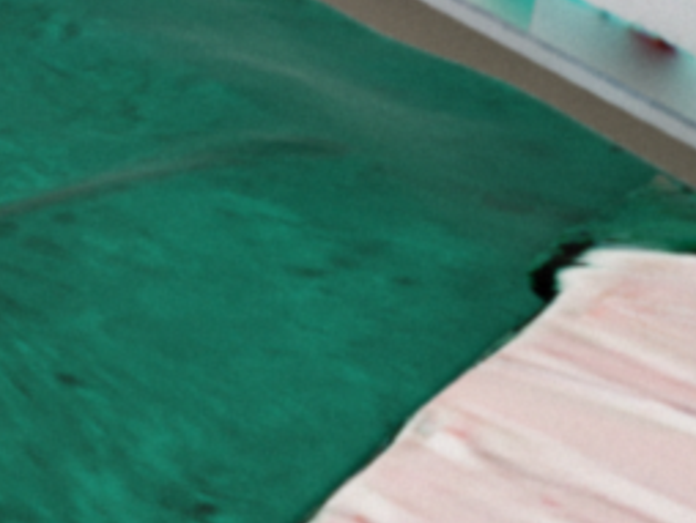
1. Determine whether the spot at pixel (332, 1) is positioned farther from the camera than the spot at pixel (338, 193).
Yes.
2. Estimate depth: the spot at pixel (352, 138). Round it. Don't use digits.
One hundred ninety-five centimetres.
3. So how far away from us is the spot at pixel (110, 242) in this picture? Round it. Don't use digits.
One hundred seventy-two centimetres.
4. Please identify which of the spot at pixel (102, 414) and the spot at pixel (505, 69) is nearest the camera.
The spot at pixel (102, 414).
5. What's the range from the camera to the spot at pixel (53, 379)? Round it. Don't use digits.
One hundred fifty-six centimetres.
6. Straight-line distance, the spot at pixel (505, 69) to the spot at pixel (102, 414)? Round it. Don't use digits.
One hundred ninety-three centimetres.
